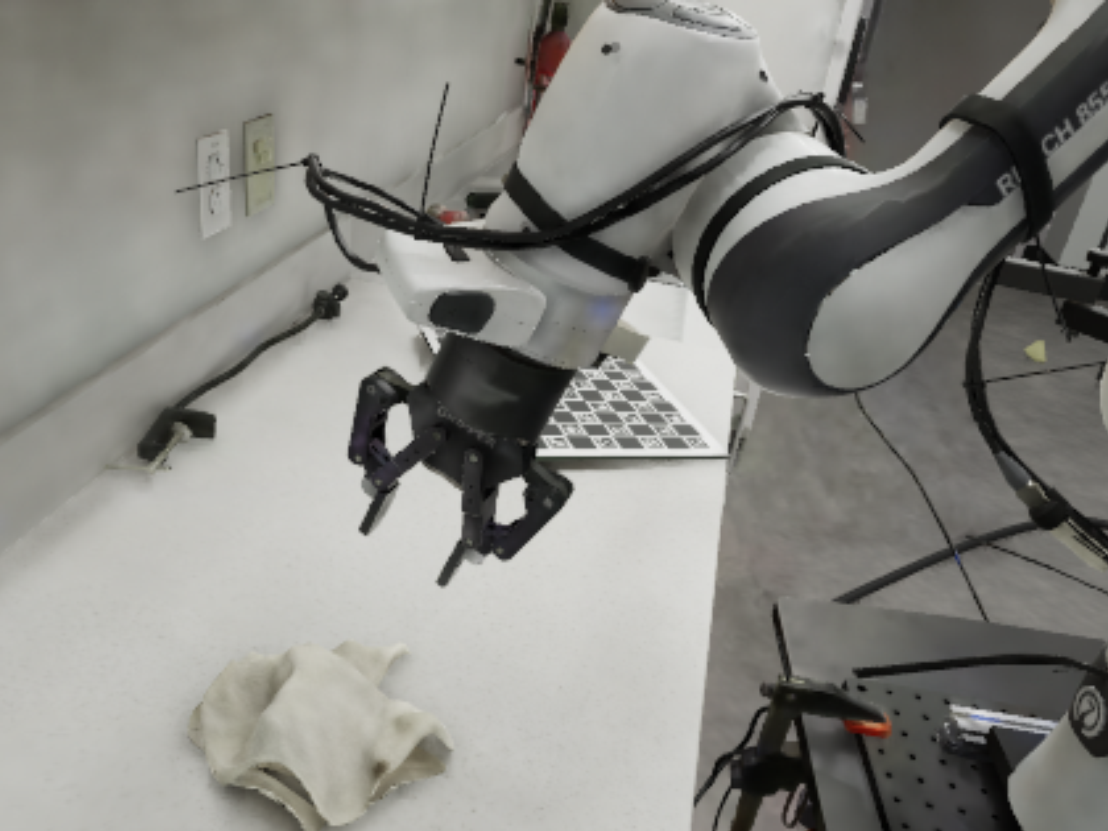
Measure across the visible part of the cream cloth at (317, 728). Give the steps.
True size: about 13.2 cm
Opposite edges: (216, 779), (384, 695)
Size in pixels = sqrt((384 - 216)^2 + (779 - 695)^2) = 188 px
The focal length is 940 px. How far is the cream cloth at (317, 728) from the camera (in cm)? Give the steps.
Depth = focal length * true size / size in pixels = 940 * 13.2 / 188 = 66.0 cm
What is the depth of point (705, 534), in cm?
96.8
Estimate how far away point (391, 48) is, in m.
1.53
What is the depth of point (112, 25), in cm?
85.3
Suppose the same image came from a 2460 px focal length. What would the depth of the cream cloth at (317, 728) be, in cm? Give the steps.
Depth = focal length * true size / size in pixels = 2460 * 13.2 / 188 = 172.7 cm
